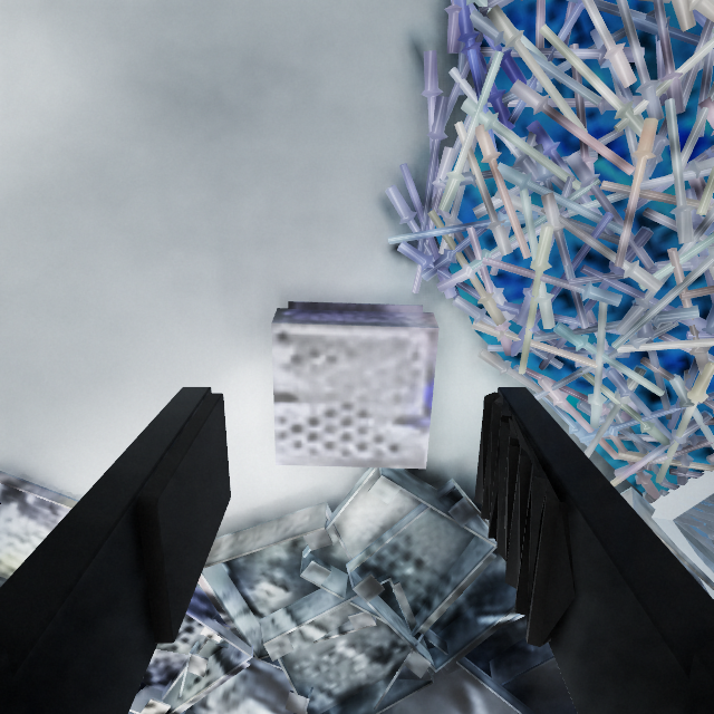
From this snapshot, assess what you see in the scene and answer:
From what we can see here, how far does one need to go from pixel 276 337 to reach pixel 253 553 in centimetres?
8.1

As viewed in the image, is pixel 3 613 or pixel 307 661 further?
pixel 307 661

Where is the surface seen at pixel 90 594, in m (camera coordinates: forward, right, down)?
(0.071, -0.033, 0.029)

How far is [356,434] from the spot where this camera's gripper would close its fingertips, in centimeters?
2.4

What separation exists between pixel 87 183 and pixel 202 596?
0.418 feet

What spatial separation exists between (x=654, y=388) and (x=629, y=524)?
8.1cm

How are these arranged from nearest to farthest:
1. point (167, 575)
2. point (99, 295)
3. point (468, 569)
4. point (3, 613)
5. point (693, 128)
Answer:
point (3, 613)
point (167, 575)
point (693, 128)
point (99, 295)
point (468, 569)

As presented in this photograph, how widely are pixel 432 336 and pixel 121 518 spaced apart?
3.45 inches

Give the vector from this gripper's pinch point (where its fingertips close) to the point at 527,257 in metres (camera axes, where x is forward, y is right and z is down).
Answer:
(0.003, 0.041, -0.044)

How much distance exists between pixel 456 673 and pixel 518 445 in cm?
11.3

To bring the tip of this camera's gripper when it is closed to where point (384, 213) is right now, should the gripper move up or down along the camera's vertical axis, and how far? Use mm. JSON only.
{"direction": "up", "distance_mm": 57}

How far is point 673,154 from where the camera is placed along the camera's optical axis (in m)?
0.123

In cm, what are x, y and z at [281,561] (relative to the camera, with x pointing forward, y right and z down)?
(18.8, -2.4, 6.7)

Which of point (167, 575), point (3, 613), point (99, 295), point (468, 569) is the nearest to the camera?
point (3, 613)

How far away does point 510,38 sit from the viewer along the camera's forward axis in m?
0.123

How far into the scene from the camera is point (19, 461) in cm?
17.4

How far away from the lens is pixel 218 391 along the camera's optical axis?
16.5 centimetres

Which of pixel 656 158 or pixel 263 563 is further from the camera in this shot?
pixel 263 563

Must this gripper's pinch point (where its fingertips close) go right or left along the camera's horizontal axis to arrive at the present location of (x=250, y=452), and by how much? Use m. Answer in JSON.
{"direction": "left", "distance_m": 0.031}

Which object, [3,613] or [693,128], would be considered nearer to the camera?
[3,613]

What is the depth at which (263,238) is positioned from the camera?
0.484 ft

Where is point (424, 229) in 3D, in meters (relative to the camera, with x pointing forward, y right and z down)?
(0.143, 0.017, -0.032)

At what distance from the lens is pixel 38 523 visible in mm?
183

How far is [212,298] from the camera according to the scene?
15.4 centimetres

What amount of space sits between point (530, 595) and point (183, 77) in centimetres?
13.0

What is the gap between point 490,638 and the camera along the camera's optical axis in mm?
189

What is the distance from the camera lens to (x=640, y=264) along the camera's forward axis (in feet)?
0.438
